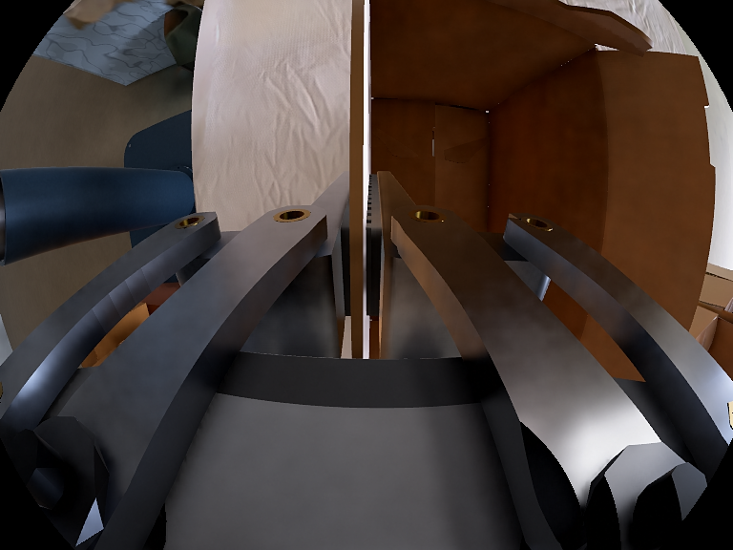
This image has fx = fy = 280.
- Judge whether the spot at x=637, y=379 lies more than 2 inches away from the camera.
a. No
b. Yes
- b
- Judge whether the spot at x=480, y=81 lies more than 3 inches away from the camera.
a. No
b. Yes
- b
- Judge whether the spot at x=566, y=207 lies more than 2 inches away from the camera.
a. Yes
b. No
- a
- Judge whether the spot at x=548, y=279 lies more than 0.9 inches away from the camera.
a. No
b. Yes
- b
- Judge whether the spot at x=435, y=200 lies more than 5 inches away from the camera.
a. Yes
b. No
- a
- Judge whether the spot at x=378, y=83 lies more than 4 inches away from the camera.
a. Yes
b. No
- a
